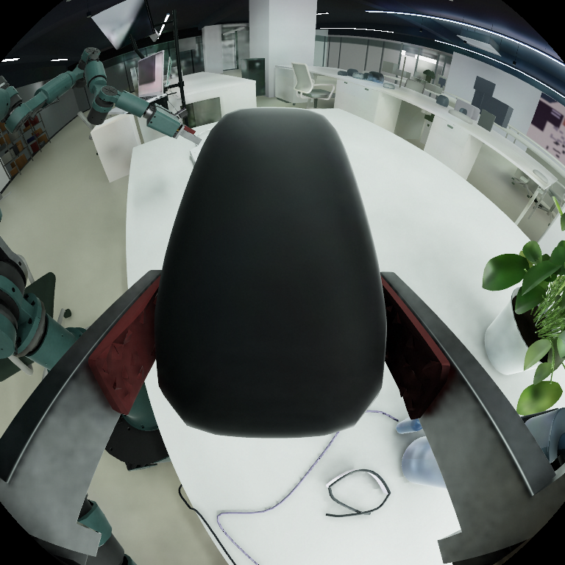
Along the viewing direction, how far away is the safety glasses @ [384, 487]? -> 223 mm.
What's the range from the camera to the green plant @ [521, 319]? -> 275 mm.
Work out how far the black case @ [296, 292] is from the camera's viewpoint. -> 45 mm.
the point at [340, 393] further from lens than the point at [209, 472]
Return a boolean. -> False
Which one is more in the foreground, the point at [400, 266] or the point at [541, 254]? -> The point at [541, 254].
